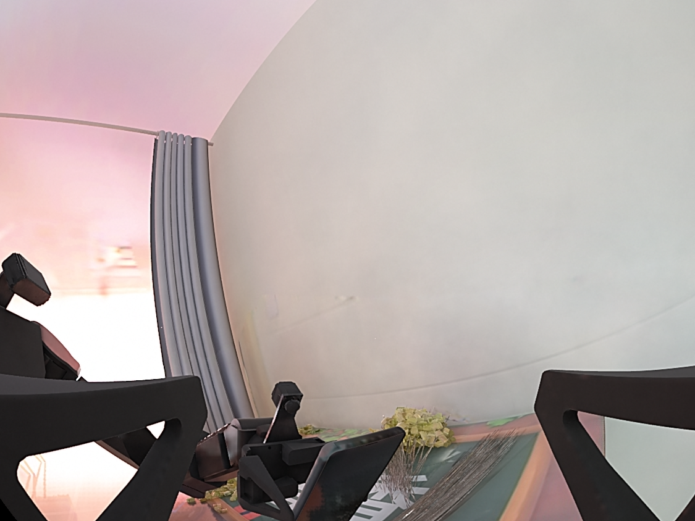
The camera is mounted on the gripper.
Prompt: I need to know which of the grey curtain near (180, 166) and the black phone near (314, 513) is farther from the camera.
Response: The grey curtain

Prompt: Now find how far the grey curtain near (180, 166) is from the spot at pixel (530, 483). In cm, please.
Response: 193.6 centimeters

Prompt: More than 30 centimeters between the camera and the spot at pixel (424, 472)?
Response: Yes

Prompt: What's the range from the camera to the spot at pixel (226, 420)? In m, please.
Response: 1.196 meters

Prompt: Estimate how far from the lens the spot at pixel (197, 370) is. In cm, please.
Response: 120.3 centimeters

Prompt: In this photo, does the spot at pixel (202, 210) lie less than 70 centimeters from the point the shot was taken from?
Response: No

